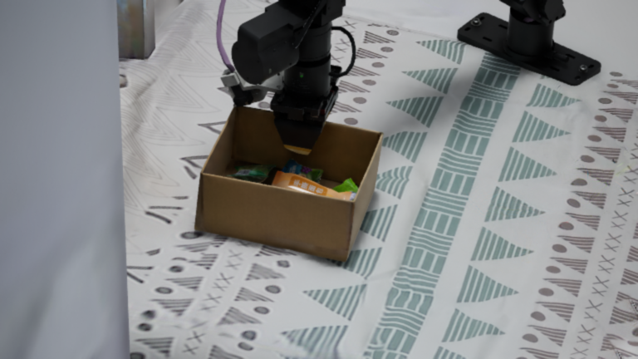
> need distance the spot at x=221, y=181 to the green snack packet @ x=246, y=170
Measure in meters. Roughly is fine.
Around 0.1 m
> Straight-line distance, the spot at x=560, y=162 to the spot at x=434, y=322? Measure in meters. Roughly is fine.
Around 0.4 m
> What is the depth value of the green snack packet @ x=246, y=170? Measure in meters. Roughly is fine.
Around 2.8 m
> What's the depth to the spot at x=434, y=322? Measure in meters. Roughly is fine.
Around 2.6 m
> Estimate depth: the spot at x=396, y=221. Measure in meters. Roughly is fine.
Around 2.7 m
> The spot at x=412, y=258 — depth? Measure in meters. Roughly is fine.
Around 2.7 m
